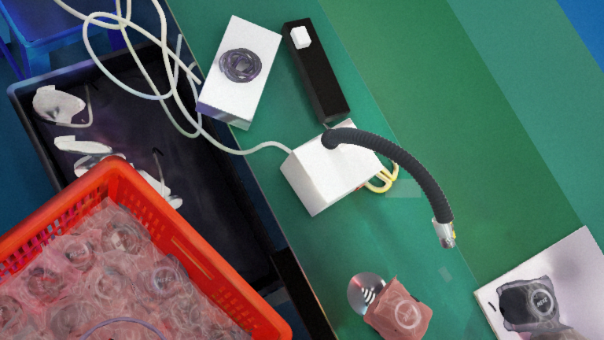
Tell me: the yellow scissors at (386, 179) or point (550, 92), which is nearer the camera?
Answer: yellow scissors at (386, 179)
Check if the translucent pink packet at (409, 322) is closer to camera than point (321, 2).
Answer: yep
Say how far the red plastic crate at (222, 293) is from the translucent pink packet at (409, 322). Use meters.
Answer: 0.37
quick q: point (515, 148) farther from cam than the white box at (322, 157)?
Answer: yep
